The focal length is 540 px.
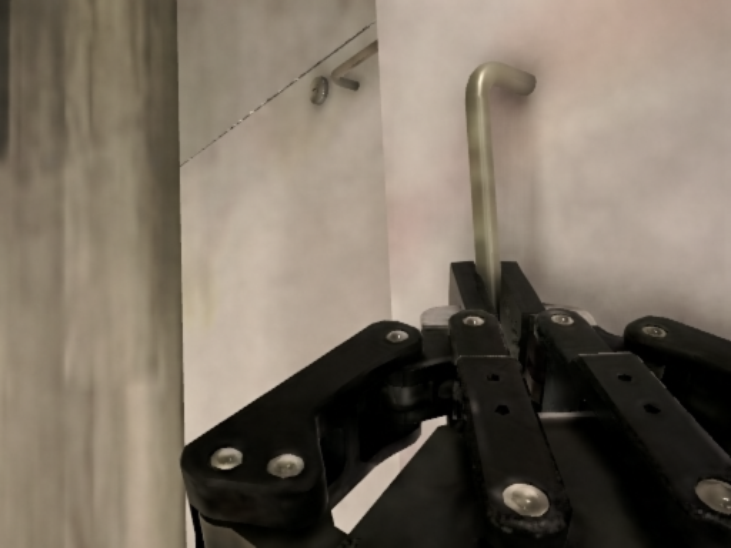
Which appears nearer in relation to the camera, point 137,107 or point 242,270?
point 242,270

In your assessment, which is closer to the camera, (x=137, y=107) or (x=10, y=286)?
(x=10, y=286)

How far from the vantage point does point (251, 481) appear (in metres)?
0.08

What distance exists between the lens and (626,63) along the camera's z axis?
0.502ft

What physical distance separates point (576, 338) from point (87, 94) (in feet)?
2.82

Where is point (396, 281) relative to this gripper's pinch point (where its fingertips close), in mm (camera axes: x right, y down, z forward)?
(-24, -2, 58)

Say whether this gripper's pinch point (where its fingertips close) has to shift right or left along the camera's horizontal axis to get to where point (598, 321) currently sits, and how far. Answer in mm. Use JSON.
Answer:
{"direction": "right", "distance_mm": 31}

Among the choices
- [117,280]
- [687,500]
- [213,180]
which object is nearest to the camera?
[687,500]

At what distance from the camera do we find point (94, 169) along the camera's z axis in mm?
790

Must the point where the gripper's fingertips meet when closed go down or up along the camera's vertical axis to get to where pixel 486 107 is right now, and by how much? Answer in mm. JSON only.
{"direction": "up", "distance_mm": 54}

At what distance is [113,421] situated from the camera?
0.77 m

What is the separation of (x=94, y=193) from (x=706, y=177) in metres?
0.81

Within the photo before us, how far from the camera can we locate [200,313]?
68.3cm

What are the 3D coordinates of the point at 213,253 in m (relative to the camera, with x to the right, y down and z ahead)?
(-0.183, -0.025, 0.653)

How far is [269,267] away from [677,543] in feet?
1.61

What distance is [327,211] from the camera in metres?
0.46

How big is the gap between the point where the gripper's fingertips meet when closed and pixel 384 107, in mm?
106

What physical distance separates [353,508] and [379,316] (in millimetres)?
155

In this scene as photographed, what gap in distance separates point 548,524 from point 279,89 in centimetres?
51.9

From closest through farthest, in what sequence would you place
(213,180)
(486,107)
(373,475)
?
(486,107), (373,475), (213,180)

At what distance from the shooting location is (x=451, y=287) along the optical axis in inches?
6.46

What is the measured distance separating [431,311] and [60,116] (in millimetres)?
806

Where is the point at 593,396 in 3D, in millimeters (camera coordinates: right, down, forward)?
(40, 21, 95)

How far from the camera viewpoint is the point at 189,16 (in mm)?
733

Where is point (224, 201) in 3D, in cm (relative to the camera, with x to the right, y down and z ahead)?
(-16.3, -8.3, 62.9)

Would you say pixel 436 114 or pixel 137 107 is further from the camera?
pixel 137 107

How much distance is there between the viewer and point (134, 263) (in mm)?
811
